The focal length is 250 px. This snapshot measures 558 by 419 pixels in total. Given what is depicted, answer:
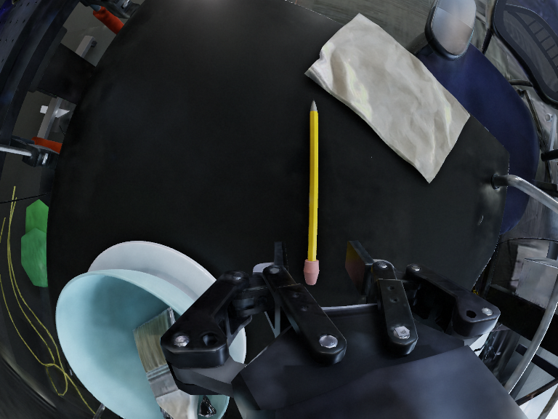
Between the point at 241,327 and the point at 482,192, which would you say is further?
the point at 482,192

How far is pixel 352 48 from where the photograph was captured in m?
0.204

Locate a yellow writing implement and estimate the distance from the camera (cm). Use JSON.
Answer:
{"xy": [311, 268], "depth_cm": 20.7}

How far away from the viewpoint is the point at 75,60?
25.3cm

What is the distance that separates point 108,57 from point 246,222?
0.248m

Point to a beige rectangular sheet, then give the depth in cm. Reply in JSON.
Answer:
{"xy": [376, 68], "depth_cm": 20.5}

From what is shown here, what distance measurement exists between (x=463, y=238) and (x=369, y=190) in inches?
5.09

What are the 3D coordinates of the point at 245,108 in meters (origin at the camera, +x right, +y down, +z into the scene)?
(-0.029, -0.090, 0.211)

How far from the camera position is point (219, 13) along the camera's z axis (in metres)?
0.204

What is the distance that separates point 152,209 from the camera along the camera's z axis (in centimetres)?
21.5

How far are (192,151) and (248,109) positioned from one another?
2.46 inches

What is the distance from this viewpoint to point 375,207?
0.716 feet

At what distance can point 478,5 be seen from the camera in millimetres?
864

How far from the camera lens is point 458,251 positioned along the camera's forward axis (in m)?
0.223

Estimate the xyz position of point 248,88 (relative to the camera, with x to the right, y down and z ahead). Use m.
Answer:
(-0.027, -0.110, 0.210)

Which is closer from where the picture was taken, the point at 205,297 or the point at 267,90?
the point at 205,297

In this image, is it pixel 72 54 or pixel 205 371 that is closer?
pixel 205 371

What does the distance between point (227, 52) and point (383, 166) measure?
0.602 ft

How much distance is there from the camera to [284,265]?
0.436ft
